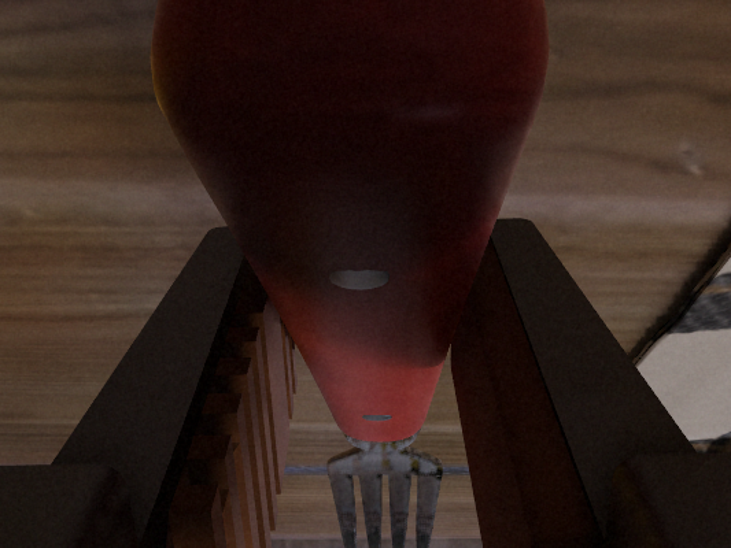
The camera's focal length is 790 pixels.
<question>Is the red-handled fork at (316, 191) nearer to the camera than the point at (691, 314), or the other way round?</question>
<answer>the red-handled fork at (316, 191)</answer>
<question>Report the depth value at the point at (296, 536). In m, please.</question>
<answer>0.609 meters</answer>
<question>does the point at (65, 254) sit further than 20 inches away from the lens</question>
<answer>nope</answer>
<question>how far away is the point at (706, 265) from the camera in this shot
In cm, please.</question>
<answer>18.8 centimeters</answer>
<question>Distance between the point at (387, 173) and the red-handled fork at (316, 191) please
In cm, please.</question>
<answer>0.3 centimeters</answer>
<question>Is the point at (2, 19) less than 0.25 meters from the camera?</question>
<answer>yep</answer>
